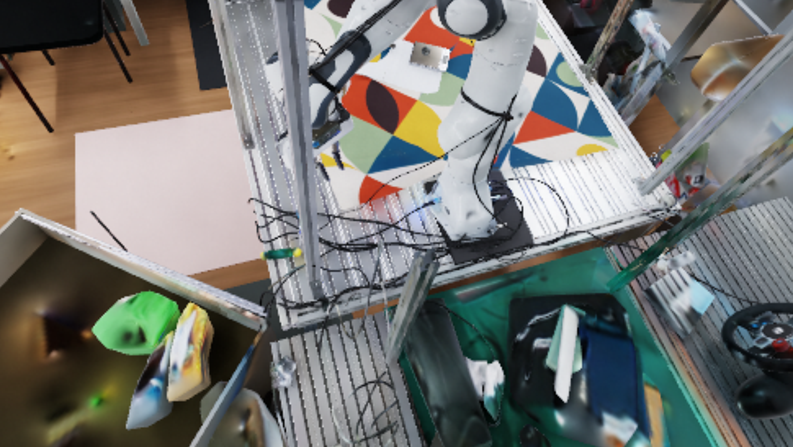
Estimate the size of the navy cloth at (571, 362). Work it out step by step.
Actual span ≈ 35.5 cm
Endpoints: (569, 294), (575, 440)
Apparent span = √((575 − 569)² + (440 − 294)²) = 146 px
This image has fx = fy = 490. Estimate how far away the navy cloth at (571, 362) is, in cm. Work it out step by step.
Depth = focal length × actual span / apparent span = 490 × 35.5 / 146 = 119.1 cm
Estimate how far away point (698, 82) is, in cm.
158.3
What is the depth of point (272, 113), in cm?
146.4
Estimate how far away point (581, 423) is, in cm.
116.6
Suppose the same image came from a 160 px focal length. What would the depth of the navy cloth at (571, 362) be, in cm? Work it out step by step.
Depth = focal length × actual span / apparent span = 160 × 35.5 / 146 = 38.9 cm
